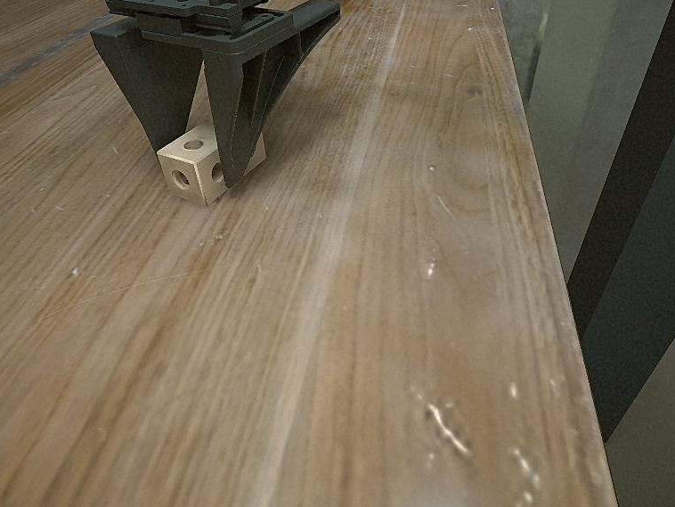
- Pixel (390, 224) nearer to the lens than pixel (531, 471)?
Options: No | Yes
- No
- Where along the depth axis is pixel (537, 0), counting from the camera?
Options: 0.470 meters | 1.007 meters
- 1.007 meters
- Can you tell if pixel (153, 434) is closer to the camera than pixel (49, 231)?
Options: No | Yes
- Yes
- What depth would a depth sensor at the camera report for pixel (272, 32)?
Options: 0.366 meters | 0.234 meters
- 0.234 meters
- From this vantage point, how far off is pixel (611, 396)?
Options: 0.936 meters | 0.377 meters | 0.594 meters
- 0.936 meters
